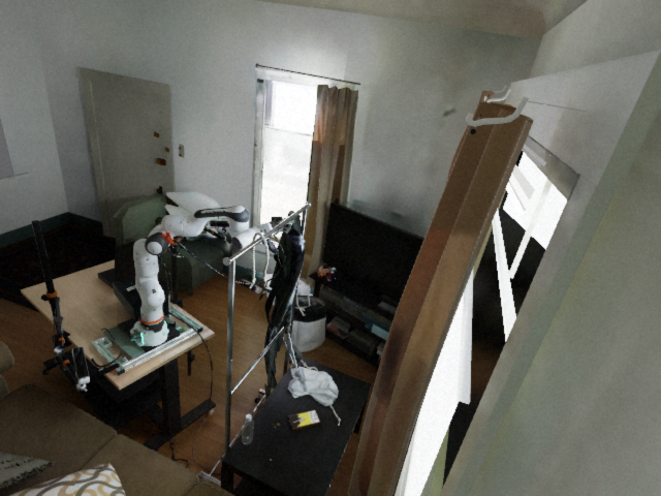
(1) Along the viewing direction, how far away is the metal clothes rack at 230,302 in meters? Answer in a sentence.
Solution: The depth is 1.59 meters.
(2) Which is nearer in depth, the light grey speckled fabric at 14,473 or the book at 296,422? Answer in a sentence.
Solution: It looks like the light grey speckled fabric is nearer.
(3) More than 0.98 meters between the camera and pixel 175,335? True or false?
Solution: True
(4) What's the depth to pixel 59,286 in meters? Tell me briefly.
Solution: Looks like 2.60 meters.
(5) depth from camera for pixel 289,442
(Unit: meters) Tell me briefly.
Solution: Estimated at 2.13 meters.
